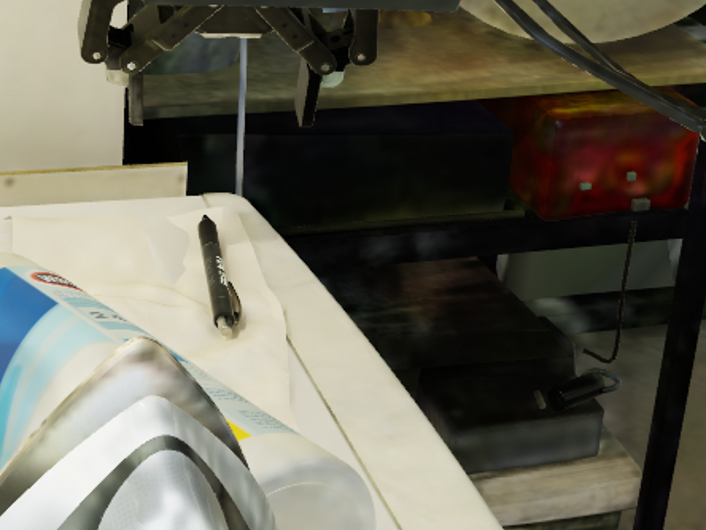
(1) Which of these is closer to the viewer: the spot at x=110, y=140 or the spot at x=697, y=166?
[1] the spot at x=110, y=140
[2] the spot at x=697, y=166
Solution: 1
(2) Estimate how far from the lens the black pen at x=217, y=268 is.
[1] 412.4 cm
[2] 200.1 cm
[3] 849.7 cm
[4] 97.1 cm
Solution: 4
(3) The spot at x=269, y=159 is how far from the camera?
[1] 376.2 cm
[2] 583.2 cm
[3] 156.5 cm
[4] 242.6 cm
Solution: 3
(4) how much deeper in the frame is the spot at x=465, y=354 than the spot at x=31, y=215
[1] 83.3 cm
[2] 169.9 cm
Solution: 1
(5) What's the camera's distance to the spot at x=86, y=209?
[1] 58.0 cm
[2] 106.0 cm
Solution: 2
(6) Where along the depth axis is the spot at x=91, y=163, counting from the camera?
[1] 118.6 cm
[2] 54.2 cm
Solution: 1
